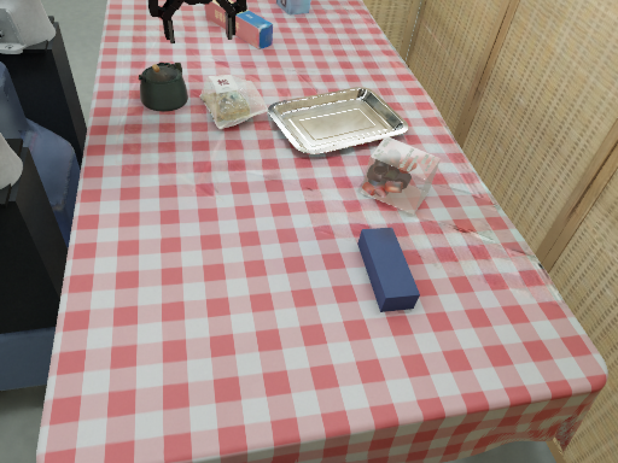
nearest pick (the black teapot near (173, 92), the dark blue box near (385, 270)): the dark blue box
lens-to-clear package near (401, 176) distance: 802 millimeters
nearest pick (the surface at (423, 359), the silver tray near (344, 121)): the surface at (423, 359)
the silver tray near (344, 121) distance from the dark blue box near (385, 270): 423 millimeters
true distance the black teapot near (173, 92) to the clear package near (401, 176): 477 millimeters
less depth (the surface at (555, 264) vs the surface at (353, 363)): the surface at (353, 363)
